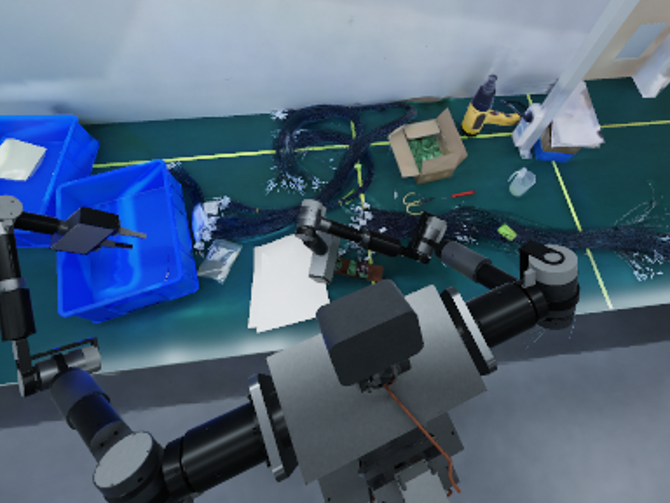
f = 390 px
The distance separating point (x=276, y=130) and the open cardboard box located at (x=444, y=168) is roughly 0.64 metres.
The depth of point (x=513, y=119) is 1.33 metres.
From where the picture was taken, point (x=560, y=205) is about 1.30 metres away.
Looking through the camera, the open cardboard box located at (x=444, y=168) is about 1.28 metres away.
